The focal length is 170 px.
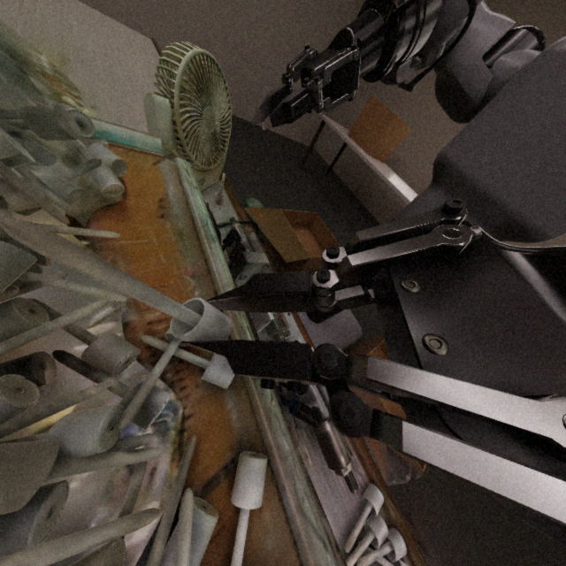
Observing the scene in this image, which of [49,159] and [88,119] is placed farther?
[88,119]

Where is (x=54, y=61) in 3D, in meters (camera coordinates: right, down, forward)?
(-0.576, -0.559, 0.424)

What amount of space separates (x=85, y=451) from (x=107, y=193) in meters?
0.200

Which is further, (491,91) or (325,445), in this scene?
(491,91)

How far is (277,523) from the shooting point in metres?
0.113

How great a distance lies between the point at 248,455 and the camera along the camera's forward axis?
4.58 inches

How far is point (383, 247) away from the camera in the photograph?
0.202 feet

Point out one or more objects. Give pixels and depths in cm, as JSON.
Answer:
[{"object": "cream fan", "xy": [202, 116], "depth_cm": 30.7}]

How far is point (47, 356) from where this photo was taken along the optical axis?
0.101 metres

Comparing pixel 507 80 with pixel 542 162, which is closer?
pixel 542 162

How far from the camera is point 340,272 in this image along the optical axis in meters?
0.066

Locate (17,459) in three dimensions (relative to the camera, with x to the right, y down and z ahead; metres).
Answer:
(-0.098, 0.065, 0.062)

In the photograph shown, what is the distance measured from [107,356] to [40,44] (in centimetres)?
90.2

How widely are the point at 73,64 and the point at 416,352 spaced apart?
94.7 cm

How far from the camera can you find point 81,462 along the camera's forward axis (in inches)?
3.03

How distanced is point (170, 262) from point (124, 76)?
82.6 cm

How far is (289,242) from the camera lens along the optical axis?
1006 millimetres

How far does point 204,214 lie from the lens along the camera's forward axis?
0.210 m
